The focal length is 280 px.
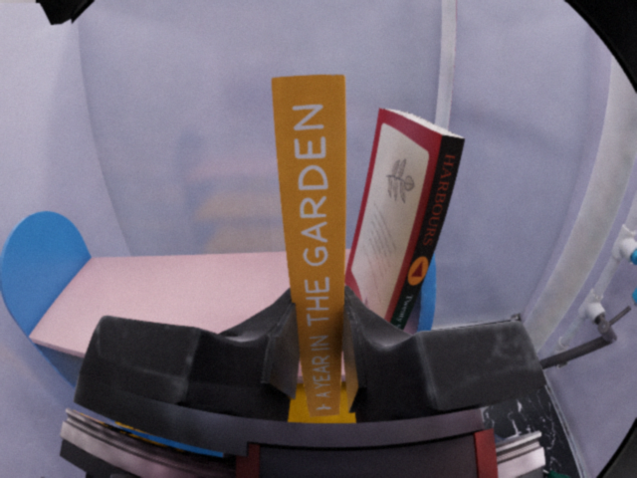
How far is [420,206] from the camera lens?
0.486ft

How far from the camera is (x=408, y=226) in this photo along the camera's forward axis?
0.165m

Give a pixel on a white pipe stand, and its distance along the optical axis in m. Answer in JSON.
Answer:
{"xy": [557, 302], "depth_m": 0.136}

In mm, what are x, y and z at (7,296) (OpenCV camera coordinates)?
(-410, 75, 196)

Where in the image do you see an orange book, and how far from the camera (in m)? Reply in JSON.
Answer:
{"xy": [305, 98], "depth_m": 0.074}

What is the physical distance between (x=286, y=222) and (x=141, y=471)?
0.267ft

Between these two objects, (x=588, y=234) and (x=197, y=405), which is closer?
(x=197, y=405)

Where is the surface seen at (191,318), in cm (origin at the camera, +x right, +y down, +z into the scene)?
(-14.3, 8.9, 28.5)

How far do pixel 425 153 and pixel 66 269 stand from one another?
1.684 feet

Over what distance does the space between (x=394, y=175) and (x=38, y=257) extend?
47.9 centimetres

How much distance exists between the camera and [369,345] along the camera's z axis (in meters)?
0.070

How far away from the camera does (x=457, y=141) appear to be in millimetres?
121

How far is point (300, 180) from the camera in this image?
0.285 feet

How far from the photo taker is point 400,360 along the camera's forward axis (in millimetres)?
42

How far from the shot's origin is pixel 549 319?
0.143m

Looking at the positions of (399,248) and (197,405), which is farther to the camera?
(399,248)

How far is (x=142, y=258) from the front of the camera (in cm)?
38.7

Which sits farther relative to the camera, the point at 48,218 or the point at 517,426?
the point at 517,426

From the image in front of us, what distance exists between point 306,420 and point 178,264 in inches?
10.93
